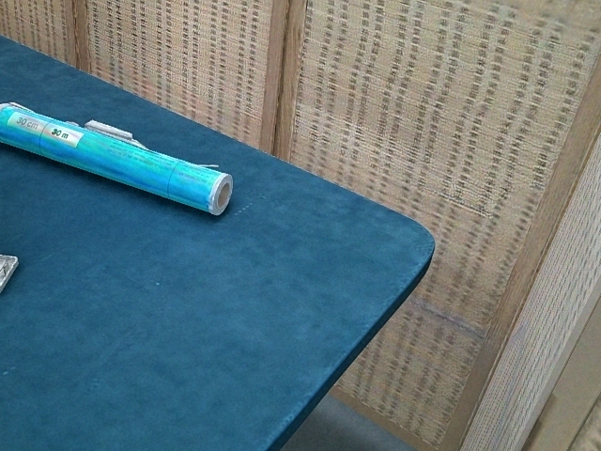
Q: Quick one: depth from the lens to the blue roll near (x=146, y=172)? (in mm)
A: Around 710 millimeters.
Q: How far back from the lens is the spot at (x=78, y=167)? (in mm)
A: Around 749 millimeters.
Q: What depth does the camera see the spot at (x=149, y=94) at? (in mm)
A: Around 1314 millimeters.
